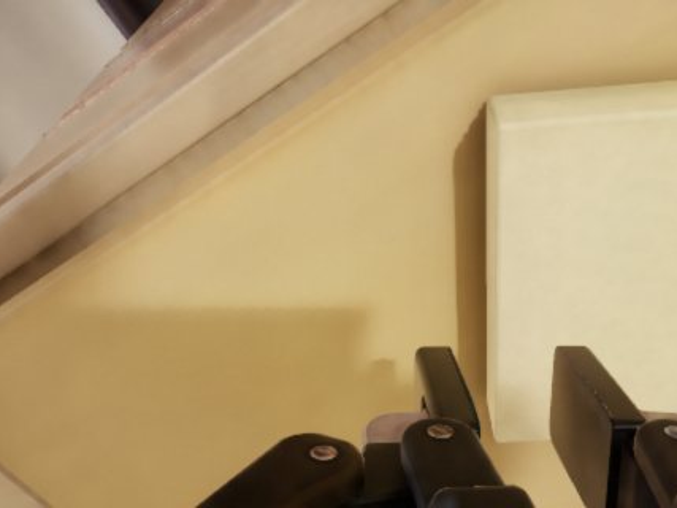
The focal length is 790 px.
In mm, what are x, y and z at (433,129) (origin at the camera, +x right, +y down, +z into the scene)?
(28, -37, 233)

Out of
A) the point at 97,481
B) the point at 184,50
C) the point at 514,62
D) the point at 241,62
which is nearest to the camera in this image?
the point at 514,62

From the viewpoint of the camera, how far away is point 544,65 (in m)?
0.22

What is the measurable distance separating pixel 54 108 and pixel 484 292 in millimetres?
517

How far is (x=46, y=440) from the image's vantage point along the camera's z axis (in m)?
0.30

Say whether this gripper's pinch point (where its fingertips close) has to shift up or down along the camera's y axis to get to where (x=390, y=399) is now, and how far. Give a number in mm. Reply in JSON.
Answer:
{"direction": "down", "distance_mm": 24}

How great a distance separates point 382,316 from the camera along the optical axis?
269mm

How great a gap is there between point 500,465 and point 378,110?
0.496 ft

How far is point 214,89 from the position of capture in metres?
0.27

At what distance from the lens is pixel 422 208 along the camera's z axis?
9.72 inches

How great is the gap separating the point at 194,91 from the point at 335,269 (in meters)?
0.08

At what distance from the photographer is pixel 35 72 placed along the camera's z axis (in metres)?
0.67

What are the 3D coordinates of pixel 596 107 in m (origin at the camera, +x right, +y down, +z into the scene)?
(0.069, -0.039, 0.211)

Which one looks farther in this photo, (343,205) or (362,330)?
(362,330)

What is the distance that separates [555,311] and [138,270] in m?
0.13

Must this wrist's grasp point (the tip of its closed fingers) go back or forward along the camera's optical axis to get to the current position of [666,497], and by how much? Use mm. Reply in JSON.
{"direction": "back", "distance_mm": 61}

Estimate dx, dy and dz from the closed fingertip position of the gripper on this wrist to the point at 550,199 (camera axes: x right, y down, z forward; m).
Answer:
(0.024, -0.043, 0.050)

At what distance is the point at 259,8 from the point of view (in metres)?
0.32

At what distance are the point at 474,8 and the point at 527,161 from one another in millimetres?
44

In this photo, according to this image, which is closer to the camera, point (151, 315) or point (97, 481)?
point (151, 315)

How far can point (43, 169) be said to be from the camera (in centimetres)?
36.1

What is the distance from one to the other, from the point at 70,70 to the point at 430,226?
567 mm

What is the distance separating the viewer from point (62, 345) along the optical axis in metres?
0.28

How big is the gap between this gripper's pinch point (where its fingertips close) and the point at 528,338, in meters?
0.08

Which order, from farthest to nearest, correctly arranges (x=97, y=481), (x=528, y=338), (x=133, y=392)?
(x=97, y=481)
(x=133, y=392)
(x=528, y=338)

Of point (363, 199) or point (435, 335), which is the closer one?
point (363, 199)

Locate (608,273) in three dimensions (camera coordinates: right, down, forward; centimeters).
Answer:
(7.8, 0.6, 23.0)
